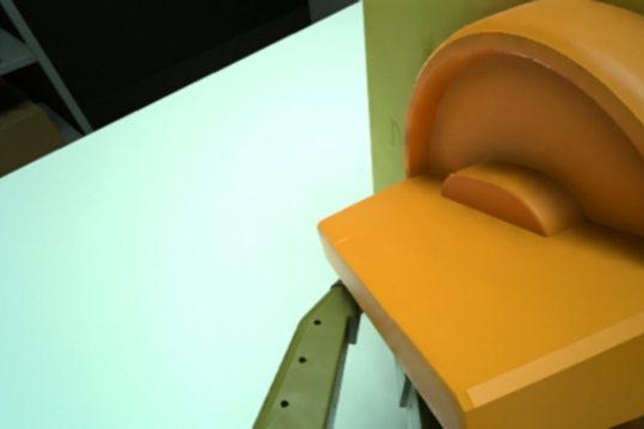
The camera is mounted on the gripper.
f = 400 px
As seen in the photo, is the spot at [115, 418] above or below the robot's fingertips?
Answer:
The spot at [115, 418] appears below the robot's fingertips in the photo.
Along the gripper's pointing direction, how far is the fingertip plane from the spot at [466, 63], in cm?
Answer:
I'd say 0.9 cm.
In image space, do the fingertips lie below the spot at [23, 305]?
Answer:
No.
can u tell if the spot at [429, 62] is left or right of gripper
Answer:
Confirmed: right.
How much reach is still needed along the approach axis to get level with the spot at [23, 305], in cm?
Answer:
The spot at [23, 305] is 9.7 cm ahead.
